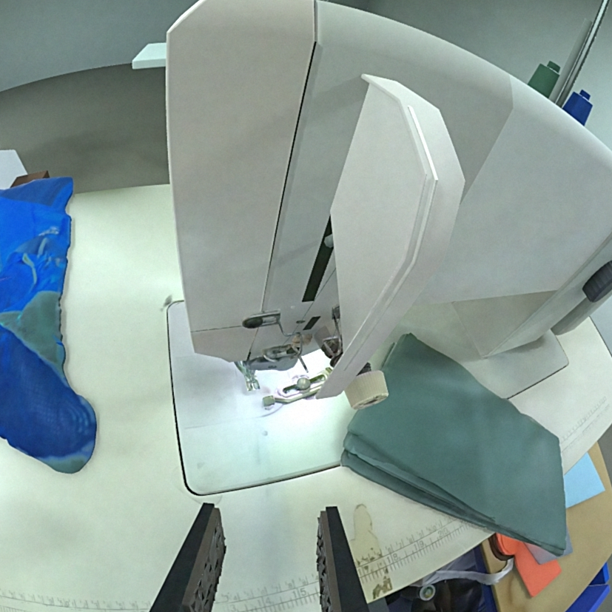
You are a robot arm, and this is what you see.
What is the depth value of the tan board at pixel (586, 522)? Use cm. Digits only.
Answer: 42.1
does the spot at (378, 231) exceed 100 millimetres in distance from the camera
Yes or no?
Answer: No
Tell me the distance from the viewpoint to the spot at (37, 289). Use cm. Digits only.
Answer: 24.5
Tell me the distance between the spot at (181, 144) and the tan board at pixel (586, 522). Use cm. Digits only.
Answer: 93.6
